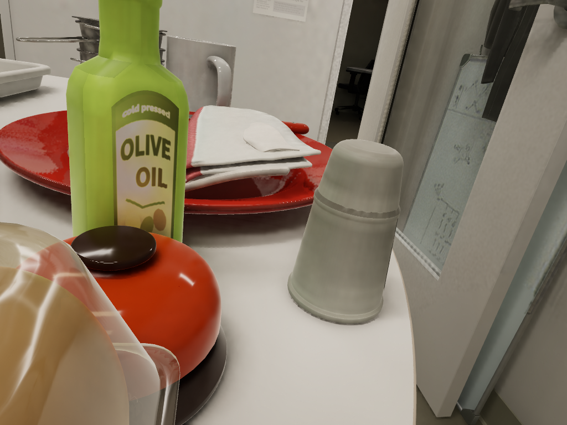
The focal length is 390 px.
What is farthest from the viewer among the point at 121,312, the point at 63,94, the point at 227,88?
the point at 63,94

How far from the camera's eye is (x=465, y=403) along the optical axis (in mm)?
1041

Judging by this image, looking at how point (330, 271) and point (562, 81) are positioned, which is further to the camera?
point (562, 81)

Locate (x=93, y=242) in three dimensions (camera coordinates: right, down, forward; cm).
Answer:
(-5.4, 0.9, 11.0)

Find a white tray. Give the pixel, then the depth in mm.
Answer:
[16, 74], 442 mm

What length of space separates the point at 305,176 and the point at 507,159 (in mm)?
723

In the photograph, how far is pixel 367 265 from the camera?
6.17 inches

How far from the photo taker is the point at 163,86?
0.137m

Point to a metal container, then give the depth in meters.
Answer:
(89, 43), 0.412 meters

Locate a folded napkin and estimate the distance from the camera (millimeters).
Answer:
(261, 154), 242 millimeters

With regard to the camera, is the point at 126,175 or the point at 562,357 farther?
the point at 562,357

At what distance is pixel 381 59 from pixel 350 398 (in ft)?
4.964

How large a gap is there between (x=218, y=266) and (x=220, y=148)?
10.0 cm

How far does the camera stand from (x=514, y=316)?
92.3cm

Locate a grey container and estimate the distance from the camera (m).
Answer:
(352,182), 0.147 m

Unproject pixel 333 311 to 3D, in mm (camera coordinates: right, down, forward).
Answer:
(21, 42, 163)

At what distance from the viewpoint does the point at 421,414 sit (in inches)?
40.59

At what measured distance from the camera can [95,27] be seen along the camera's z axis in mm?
388

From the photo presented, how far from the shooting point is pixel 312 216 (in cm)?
16.4

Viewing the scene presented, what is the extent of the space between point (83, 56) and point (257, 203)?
0.338 metres

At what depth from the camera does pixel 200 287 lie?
0.115 meters
